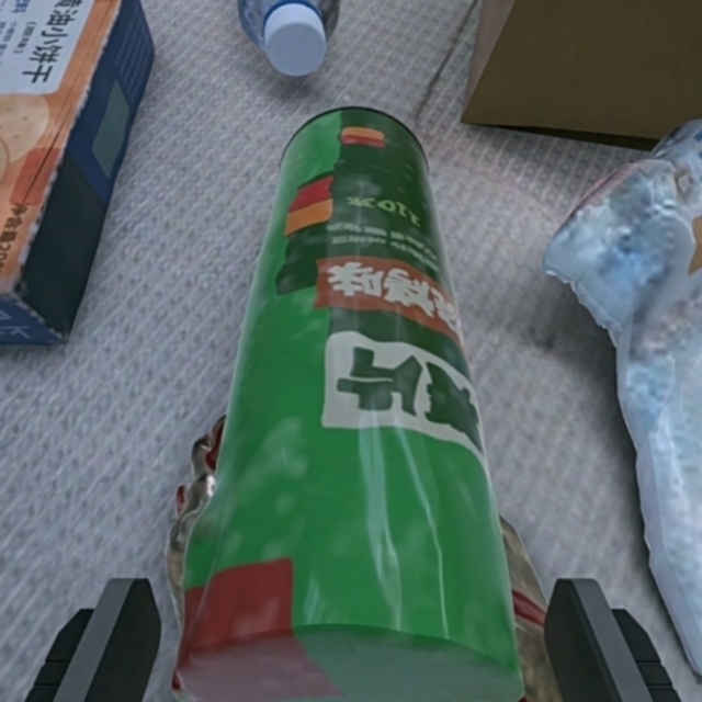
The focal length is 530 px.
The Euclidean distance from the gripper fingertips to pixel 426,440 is 39mm.
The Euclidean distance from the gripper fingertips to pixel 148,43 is 325mm.
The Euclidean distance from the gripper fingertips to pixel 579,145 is 272mm.
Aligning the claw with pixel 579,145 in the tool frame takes 126mm right and 56mm up.
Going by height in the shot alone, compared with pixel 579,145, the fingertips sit lower.
